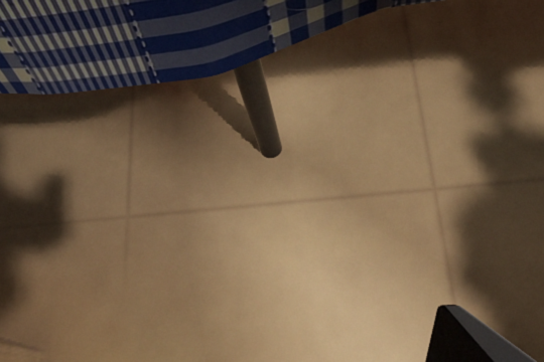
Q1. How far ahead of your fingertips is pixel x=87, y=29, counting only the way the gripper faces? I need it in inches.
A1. I'd say 8.3 in.

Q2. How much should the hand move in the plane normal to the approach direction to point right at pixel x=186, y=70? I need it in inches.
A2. It's 1.0 in to the left and 1.5 in down in the gripper's frame.

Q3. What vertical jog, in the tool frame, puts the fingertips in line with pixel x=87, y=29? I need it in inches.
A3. It's 0.5 in down in the gripper's frame.

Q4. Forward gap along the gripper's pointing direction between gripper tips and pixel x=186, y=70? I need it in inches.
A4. 8.7 in more.

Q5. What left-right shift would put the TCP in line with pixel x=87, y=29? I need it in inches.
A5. Should be 2.8 in to the left.

